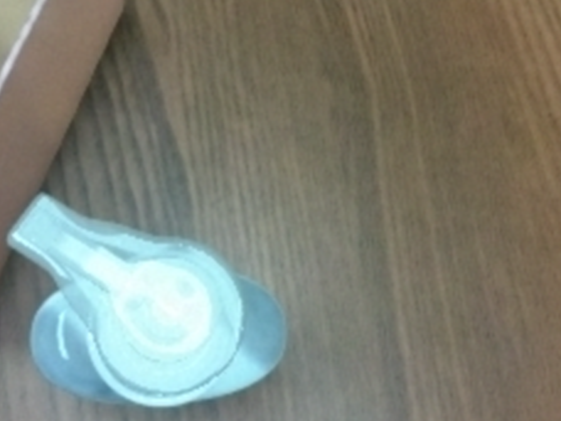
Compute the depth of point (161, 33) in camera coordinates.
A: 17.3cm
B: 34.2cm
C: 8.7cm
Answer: B: 34.2cm
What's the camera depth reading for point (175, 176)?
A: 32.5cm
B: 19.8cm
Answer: A: 32.5cm
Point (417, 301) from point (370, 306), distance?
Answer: 2.3cm
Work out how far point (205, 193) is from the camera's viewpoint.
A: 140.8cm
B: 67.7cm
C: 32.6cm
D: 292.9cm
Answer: C: 32.6cm
